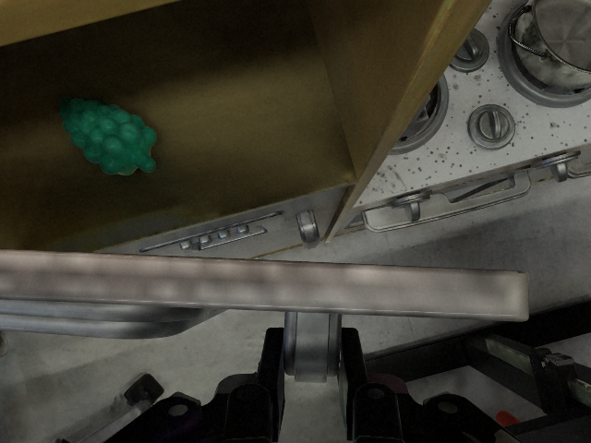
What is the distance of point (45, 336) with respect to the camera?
1.071 meters

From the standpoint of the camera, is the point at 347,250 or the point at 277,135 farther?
the point at 347,250

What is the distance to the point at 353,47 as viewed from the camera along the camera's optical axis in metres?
0.229

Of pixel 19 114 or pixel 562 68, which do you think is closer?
pixel 19 114

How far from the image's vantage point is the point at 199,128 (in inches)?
13.20

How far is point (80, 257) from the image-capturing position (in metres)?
0.082

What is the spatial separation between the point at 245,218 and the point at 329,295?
33.0cm

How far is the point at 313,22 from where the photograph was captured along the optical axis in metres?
0.336

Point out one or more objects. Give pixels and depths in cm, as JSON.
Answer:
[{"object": "oven knob", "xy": [560, 172], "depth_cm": 54.4}, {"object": "door", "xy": [309, 299], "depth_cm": 8.0}, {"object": "hob knob", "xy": [494, 125], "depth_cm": 49.5}]

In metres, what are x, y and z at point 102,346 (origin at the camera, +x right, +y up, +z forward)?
(-0.441, -0.286, 1.065)

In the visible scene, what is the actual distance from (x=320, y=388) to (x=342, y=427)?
99 millimetres

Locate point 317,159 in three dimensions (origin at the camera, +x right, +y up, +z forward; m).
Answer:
(0.016, 0.045, 0.330)

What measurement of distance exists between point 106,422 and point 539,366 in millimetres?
959

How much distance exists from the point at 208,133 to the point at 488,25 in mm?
384

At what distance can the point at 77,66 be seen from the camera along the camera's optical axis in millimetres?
343

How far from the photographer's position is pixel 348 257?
1.069 meters

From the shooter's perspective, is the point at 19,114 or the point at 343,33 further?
the point at 19,114

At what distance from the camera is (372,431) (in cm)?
11.3
